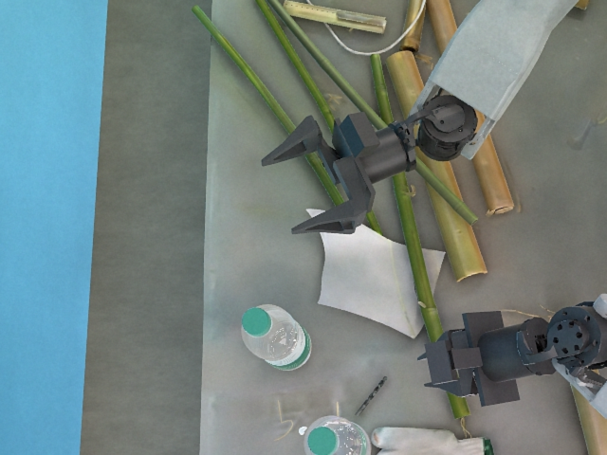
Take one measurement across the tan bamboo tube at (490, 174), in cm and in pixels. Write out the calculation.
Real span ≈ 3.3 cm
Endpoints: (478, 179), (502, 171)
Span in the image = √((502 − 478)² + (179 − 171)²) = 25 px
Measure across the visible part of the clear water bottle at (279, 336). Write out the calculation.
Real span ≈ 5.7 cm
Endpoints: (262, 358), (293, 319)
Span in the image = √((293 − 262)² + (358 − 319)²) = 50 px
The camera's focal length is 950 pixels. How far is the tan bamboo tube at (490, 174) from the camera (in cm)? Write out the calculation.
Distance = focal length × real span / span in the image = 950 × 3.3 / 25 = 125.4 cm
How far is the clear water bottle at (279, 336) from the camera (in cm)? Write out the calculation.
Distance = focal length × real span / span in the image = 950 × 5.7 / 50 = 108.3 cm
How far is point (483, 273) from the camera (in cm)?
121.7
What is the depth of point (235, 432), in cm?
121.7
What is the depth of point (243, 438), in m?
1.214
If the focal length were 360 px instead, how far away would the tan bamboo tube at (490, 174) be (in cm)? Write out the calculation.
Distance = focal length × real span / span in the image = 360 × 3.3 / 25 = 47.5 cm
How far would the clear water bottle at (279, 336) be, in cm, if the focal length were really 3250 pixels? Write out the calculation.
Distance = focal length × real span / span in the image = 3250 × 5.7 / 50 = 370.5 cm
